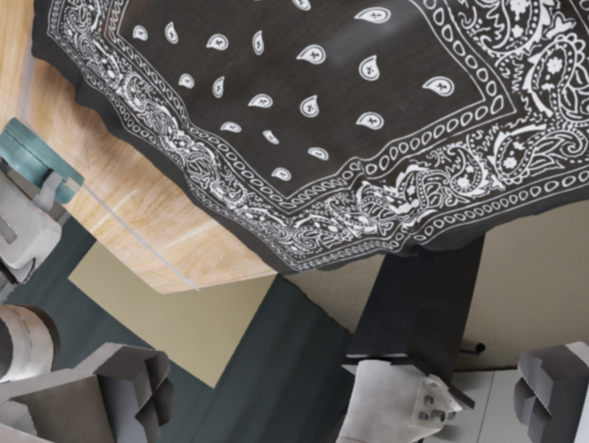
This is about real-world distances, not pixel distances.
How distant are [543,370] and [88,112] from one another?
1.927ft

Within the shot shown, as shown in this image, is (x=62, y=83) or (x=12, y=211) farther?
(x=62, y=83)

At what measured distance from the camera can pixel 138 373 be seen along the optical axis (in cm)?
7.9

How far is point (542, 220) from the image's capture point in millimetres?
1413

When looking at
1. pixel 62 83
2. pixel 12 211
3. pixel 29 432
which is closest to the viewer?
pixel 29 432

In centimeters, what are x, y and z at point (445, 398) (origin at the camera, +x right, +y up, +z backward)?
(25.8, -32.3, -69.2)

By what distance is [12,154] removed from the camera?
1.390 ft

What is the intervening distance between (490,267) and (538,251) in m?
0.249

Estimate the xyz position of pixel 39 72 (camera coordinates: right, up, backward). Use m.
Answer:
(-0.372, 0.197, -0.517)

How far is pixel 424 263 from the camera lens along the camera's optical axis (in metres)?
0.767

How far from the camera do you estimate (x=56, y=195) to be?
1.631 feet

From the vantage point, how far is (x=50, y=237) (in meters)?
0.437

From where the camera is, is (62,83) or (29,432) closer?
(29,432)

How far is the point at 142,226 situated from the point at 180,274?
13.3cm

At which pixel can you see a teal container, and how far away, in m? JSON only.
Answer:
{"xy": [22, 156], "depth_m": 0.424}

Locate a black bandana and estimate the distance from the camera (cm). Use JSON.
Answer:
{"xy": [500, 32], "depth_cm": 21.5}

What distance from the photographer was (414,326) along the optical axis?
677 mm

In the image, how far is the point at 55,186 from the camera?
18.48 inches

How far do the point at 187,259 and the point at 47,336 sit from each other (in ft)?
0.941
